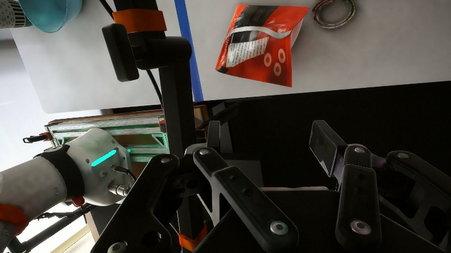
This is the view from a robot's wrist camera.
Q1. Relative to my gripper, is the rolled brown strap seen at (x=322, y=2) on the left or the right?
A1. right

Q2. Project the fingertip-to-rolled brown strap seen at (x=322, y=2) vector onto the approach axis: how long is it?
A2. 0.240 meters

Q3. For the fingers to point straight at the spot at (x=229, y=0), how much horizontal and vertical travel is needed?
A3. left: 0.016 meters; up: 0.093 meters

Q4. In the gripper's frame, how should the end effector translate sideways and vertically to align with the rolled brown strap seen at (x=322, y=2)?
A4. right: 0.119 meters; up: 0.087 meters

